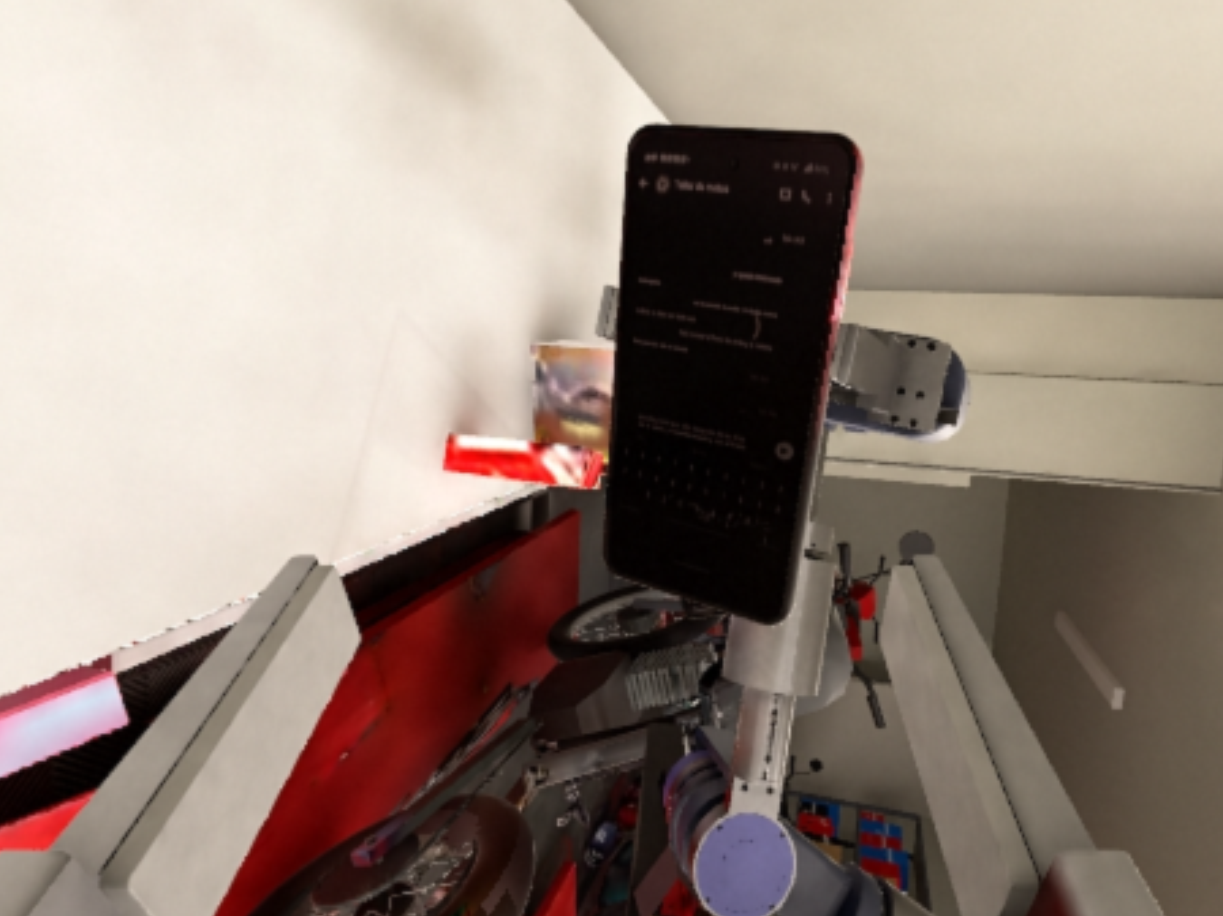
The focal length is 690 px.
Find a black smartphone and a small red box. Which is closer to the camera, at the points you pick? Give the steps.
Black smartphone: at (713, 368), depth ≈ 23.8 cm
Small red box: at (580, 468), depth ≈ 42.5 cm
Depths: 23.8 < 42.5
Closer: black smartphone
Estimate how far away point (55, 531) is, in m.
0.230
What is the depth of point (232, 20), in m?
0.278
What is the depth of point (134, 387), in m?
0.251
